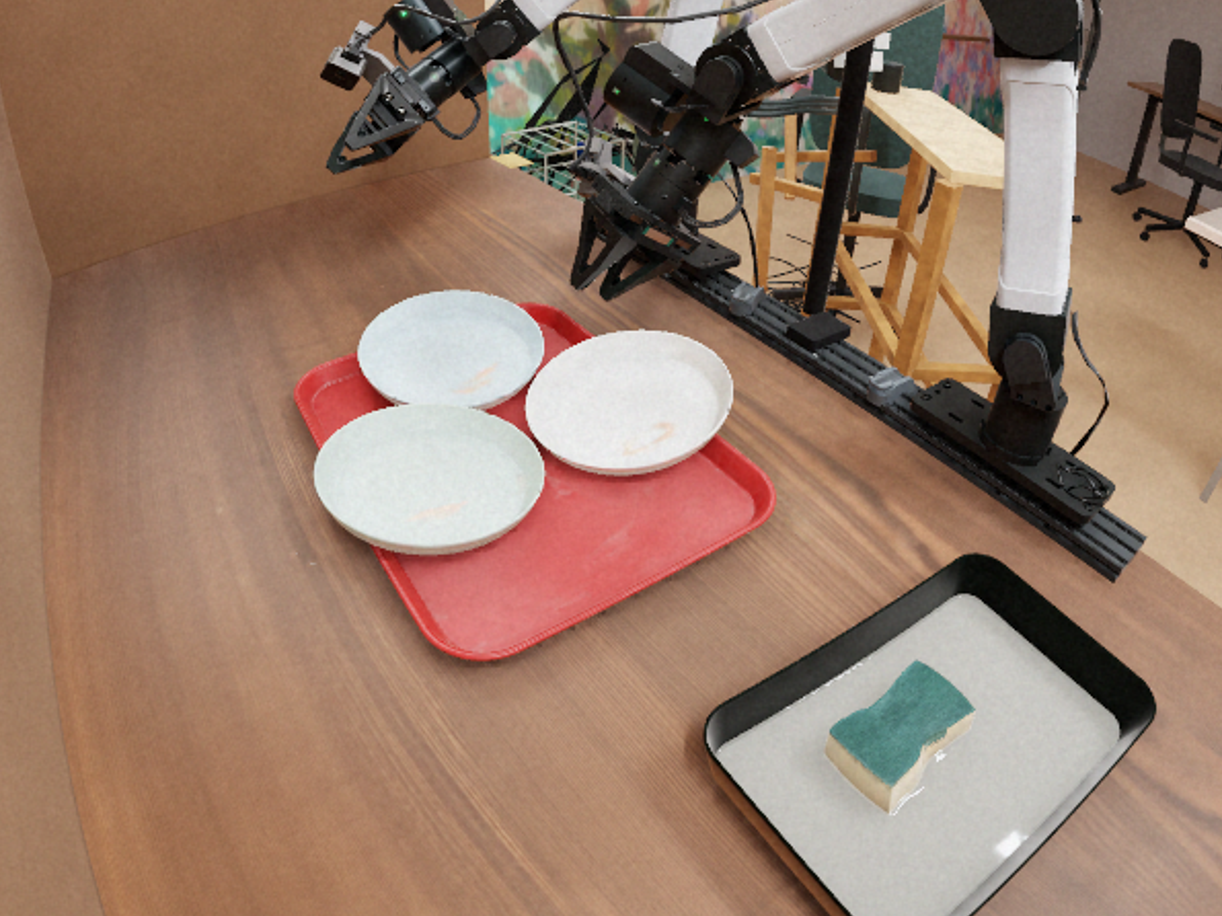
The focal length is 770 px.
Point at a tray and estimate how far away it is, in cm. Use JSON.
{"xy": [970, 818], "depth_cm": 39.9}
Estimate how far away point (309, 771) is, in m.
0.398
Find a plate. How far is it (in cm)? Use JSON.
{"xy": [461, 331], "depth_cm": 77.2}
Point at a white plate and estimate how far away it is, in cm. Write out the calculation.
Location: (650, 395)
Endpoints: (525, 402), (730, 402)
Size in pixels = 730 − 525 = 205 px
Physical size ≈ 18.3 cm
Depth = focal length × physical size / size in pixels = 770 × 18.3 / 205 = 68.7 cm
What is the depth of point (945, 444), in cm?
67.8
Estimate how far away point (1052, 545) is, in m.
0.605
